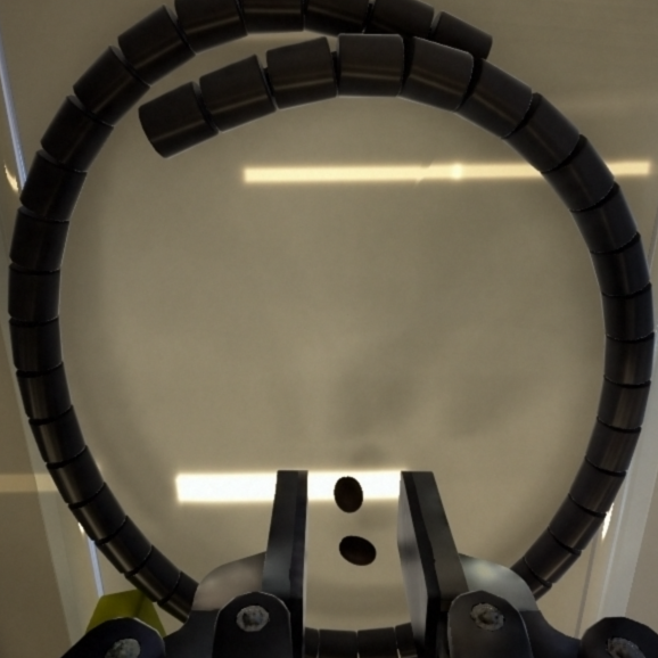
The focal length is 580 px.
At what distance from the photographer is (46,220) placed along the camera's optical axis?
0.117m

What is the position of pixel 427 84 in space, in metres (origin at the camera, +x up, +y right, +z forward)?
(0.042, 0.017, 0.100)

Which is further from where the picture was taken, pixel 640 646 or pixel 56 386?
pixel 56 386

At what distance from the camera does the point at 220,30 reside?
105 mm

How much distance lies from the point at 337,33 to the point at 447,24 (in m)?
0.020

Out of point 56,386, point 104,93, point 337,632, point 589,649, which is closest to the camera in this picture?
point 589,649

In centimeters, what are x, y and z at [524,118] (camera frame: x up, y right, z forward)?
(3.8, 3.5, 10.5)

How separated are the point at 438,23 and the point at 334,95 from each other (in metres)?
0.024

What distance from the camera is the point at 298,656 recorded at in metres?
0.105

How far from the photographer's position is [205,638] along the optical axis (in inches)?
3.72

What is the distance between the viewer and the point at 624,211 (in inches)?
4.53

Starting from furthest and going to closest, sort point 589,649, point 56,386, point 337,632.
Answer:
point 337,632
point 56,386
point 589,649

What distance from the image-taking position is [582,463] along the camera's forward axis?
149mm

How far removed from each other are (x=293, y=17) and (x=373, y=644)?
15.8cm

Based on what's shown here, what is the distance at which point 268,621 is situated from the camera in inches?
3.60

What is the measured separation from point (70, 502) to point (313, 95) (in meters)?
0.111

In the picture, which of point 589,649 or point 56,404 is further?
point 56,404

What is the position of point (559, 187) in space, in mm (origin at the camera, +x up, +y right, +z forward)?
(28, 45, 113)

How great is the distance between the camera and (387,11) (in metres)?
0.103

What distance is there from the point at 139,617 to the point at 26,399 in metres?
0.068

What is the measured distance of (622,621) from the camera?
9.1 centimetres

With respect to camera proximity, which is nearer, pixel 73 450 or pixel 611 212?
pixel 611 212

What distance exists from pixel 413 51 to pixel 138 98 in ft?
0.175
